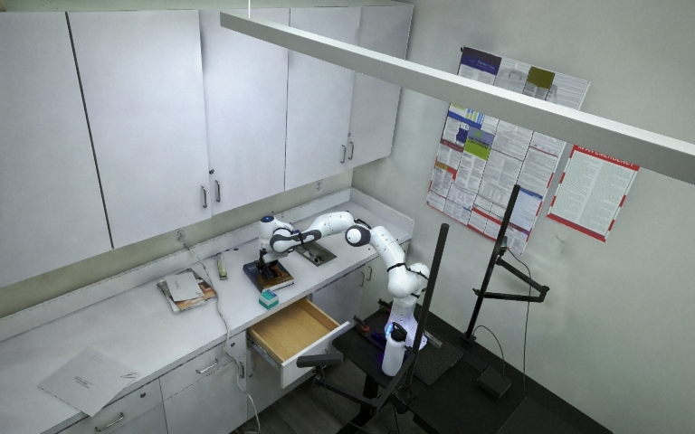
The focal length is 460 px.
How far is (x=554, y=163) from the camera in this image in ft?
7.633

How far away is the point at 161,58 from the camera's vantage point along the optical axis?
67.39 inches

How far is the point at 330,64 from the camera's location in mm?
2326

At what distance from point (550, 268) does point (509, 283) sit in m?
0.283

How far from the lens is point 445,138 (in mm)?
2733

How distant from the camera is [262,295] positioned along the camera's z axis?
238.8 cm

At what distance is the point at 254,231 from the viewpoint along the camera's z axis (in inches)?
113.94

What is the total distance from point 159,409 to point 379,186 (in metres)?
1.906

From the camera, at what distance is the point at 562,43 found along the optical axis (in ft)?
7.015

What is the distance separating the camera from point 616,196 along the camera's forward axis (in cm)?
217.3

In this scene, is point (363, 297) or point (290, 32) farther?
point (363, 297)

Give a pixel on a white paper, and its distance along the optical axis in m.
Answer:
(71, 384), 1.891 m

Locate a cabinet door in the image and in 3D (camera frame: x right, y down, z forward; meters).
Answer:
[235,63], at (-0.470, -0.645, 1.951)

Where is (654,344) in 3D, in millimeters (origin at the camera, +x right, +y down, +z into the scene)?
(1497, 624, 2260)

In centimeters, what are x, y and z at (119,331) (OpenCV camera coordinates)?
(-106.1, 53.4, 216.2)

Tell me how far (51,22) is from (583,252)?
8.027ft

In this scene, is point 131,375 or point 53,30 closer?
point 53,30

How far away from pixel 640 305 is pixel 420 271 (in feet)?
3.607

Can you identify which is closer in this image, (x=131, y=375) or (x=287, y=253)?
(x=131, y=375)

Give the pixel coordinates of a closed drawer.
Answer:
(171, 377)
